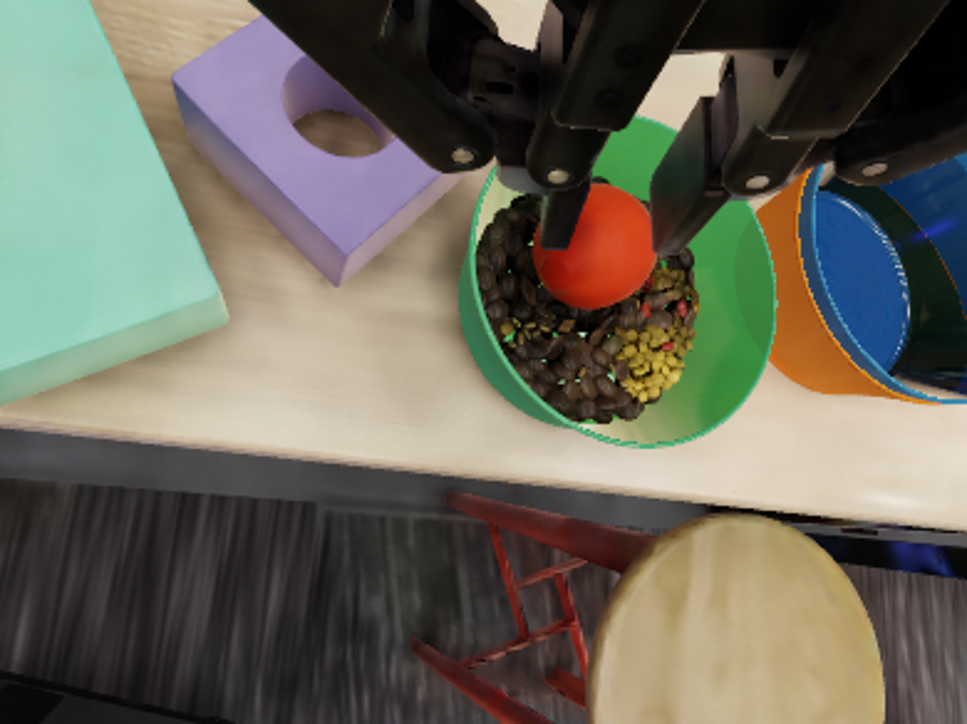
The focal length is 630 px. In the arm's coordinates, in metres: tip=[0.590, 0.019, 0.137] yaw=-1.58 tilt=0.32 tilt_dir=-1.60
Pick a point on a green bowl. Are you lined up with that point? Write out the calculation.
Green bowl: at (747, 291)
Where the gripper would land: (509, 295)
Error right in the image ~ 0.090 m
Error up in the image ~ 0.009 m
Image right, in the arm's axes = (cos(yaw), sin(yaw)) = (cos(-1.58), sin(-1.58)) = (-0.009, -1.000)
Image up, in the arm's axes = (-sin(yaw), cos(yaw)) = (1.000, -0.009)
Move = error right * image right + error up * image up = 0.090 * (-0.009, -1.000) + 0.009 * (1.000, -0.009) = (0.008, -0.090) m
Target = tip + move = (0.590, 0.019) + (0.008, -0.090) = (0.598, -0.071) m
Length of the move = sqrt(0.008**2 + (-0.090)**2) = 0.090 m
Lined up (within 0.02 m)? 0.090 >= 0.02, so no
